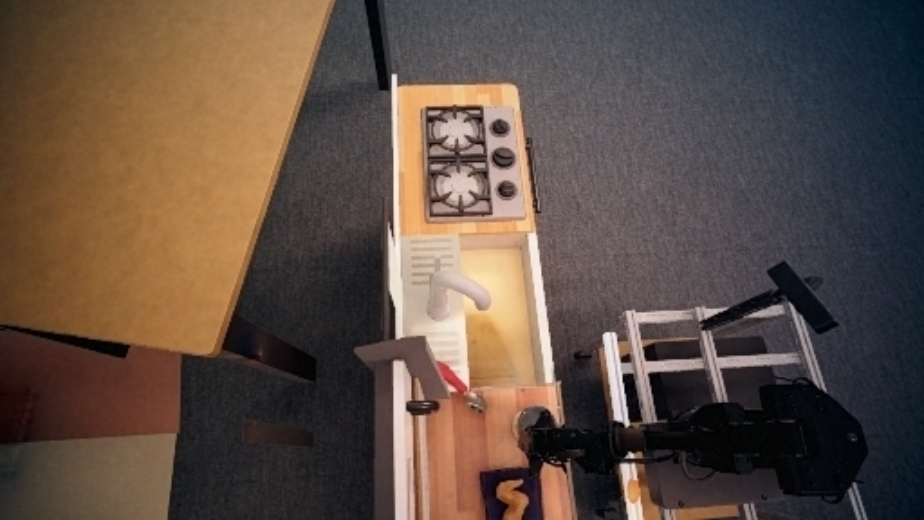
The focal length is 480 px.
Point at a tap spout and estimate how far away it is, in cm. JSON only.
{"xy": [479, 293], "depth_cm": 72.4}
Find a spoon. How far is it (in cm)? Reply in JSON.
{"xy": [475, 405], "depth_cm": 86.9}
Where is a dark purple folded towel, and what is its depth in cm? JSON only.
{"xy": [536, 513], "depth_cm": 80.1}
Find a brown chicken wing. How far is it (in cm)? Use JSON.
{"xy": [504, 488], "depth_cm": 79.7}
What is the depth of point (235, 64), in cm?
88.0
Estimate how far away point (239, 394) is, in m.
1.35
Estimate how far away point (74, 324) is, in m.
0.70
